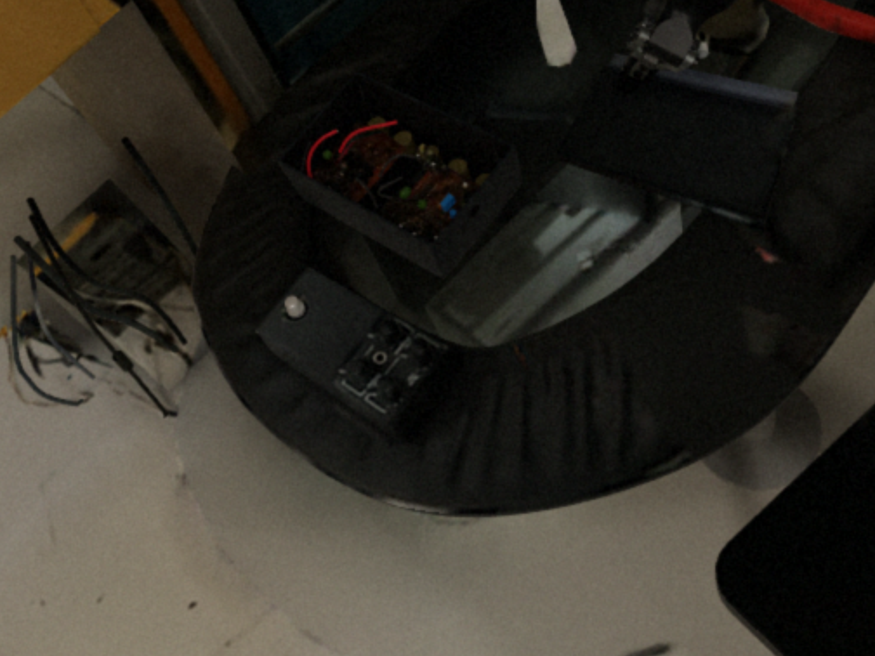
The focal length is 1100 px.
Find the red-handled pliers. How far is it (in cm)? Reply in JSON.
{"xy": [820, 9], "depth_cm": 74.5}
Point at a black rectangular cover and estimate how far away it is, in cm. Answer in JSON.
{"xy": [730, 158], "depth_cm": 72.1}
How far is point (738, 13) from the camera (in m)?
0.779
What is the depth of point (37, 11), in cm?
65.0
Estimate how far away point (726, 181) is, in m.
0.713
